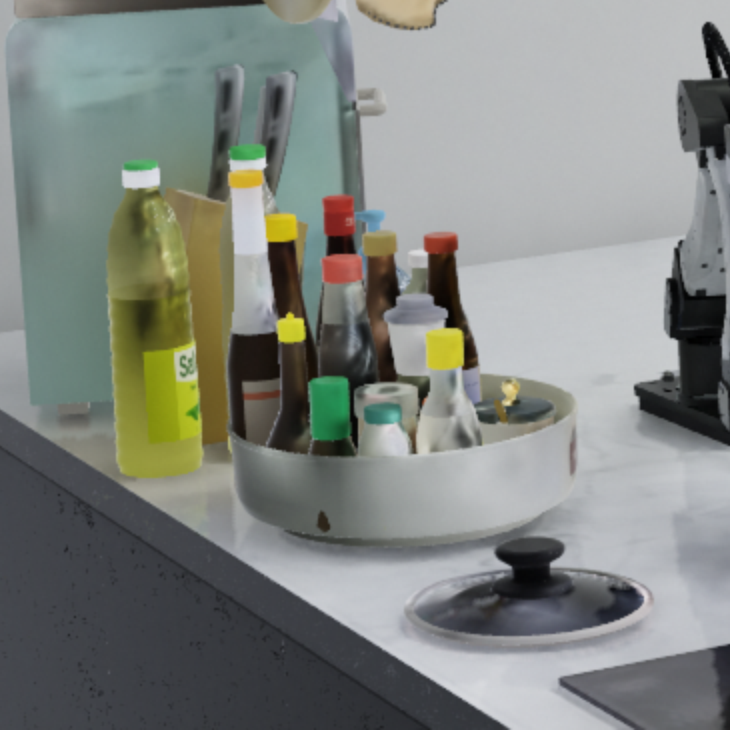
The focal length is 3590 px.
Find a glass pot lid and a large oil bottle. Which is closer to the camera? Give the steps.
Glass pot lid: at (597, 603), depth ~ 273.6 cm
Large oil bottle: at (149, 431), depth ~ 325.1 cm
Comparison: 273.6 < 325.1
Closer: glass pot lid
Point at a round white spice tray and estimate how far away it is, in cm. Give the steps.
Pixel: (373, 497)
Opposite edges: (238, 498), (577, 439)
Size in pixels = sqrt((577 - 238)**2 + (498 - 439)**2) = 344 px
Real size ~ 29.1 cm
Distance = focal length * real size / size in pixels = 3590 * 29.1 / 344 = 303.7 cm
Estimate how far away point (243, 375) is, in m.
3.053
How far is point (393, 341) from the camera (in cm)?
304.7
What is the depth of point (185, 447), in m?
3.262
